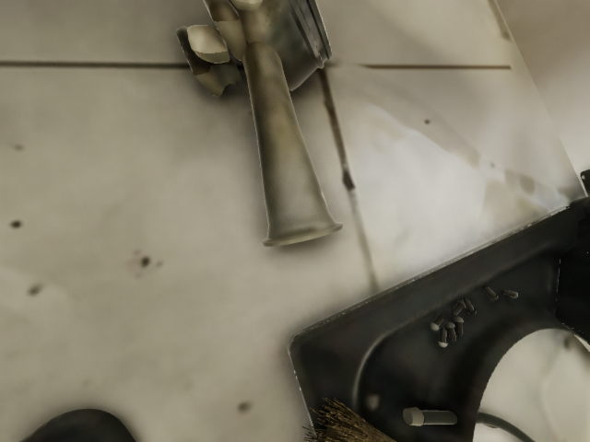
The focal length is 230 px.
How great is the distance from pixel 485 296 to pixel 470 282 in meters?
0.021

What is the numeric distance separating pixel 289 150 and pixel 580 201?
0.209 m

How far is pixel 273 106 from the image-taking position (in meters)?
0.091

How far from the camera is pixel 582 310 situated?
4.99 inches

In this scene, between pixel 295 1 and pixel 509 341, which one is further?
pixel 509 341

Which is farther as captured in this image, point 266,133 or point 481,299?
point 481,299

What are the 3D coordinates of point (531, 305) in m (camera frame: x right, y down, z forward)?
(0.139, 0.049, 0.133)

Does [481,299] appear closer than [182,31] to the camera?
No

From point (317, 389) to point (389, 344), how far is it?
1.64 inches

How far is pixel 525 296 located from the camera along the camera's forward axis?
13.5 cm

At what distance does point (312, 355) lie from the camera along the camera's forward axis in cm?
9.3

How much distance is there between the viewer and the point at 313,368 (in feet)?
0.302

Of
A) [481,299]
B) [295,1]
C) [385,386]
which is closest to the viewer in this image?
[295,1]

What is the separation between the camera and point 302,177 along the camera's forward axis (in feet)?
0.288

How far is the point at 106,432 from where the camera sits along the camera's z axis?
77mm

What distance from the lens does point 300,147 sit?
9.2 centimetres

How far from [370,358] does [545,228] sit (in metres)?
0.137

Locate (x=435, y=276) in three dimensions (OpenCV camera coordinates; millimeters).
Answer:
(71, 28, 114)

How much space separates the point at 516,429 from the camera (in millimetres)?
112

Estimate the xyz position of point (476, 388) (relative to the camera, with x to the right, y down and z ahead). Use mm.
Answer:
(82, 76, 102)

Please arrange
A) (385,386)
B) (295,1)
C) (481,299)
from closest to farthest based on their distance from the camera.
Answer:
(295,1) → (385,386) → (481,299)

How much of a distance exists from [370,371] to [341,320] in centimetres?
3.1
